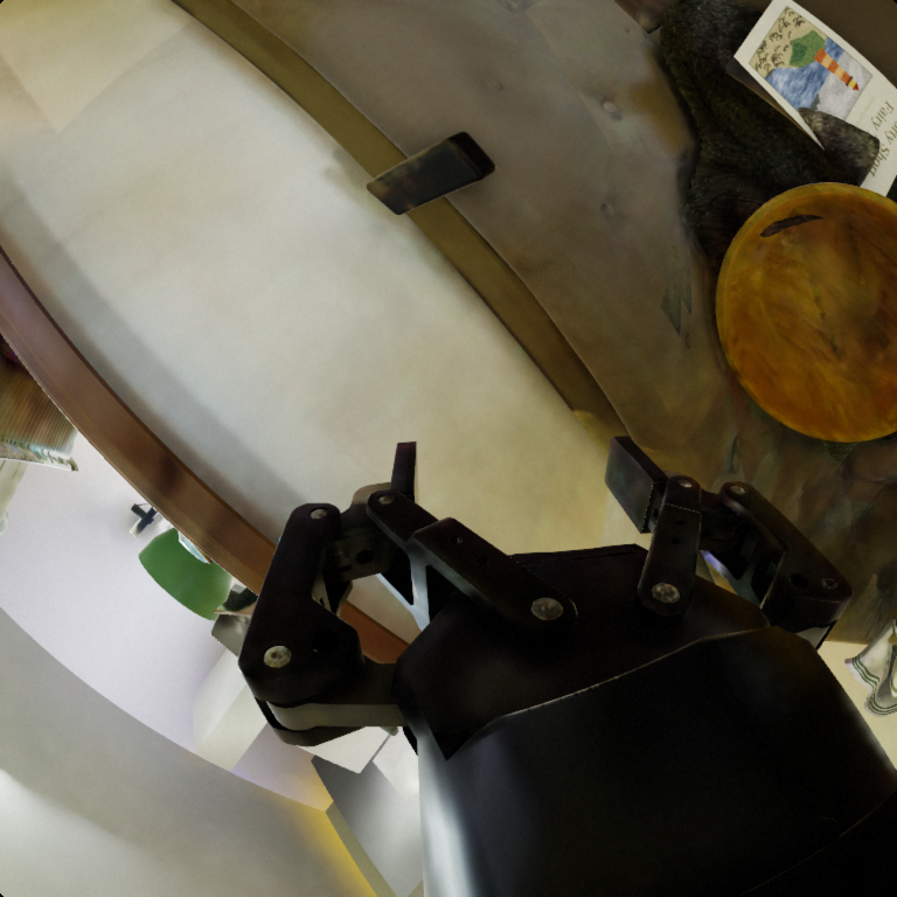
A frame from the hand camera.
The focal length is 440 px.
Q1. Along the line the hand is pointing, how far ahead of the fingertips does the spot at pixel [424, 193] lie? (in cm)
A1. ~22 cm

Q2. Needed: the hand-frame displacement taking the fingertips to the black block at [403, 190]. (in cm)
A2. Left by 5 cm / up by 13 cm / forward by 23 cm

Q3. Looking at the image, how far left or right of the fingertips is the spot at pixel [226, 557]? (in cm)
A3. Left by 17 cm

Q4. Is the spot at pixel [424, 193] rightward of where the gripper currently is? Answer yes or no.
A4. No

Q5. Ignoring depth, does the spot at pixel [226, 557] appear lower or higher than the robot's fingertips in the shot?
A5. Lower

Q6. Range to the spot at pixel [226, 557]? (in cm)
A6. ~25 cm

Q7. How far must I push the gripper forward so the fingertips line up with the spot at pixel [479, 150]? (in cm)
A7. ~19 cm

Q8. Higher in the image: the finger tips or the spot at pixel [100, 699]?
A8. The finger tips

